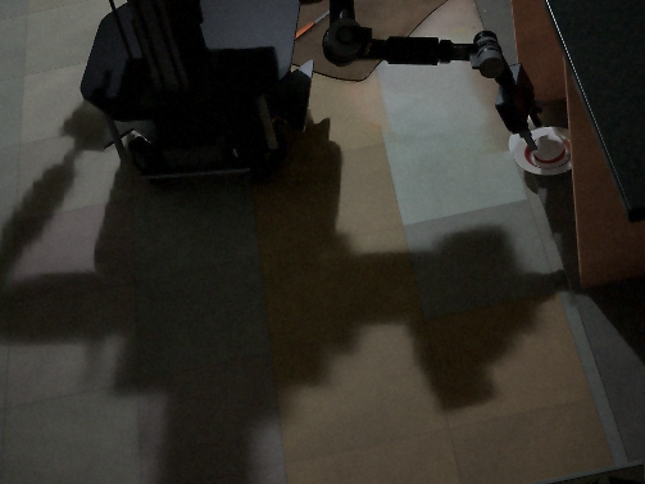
**distance camera the small white bowl at pixel (555, 155)
(in m) Number only.**
3.38

**distance camera pixel (321, 157)
(in m) Number only.**
3.61

**distance camera pixel (33, 114)
(in m) Number only.**
3.95

**distance camera pixel (375, 242)
(in m) Number only.**
3.36

**distance camera pixel (381, 226)
(in m) Number only.**
3.40

**distance camera pixel (437, 46)
(in m) Number only.**
3.15

**What distance is pixel (96, 230) from the camera at? (in m) Number only.**
3.57

**What's the depth to pixel (205, 446)? (in m) Number only.**
3.03

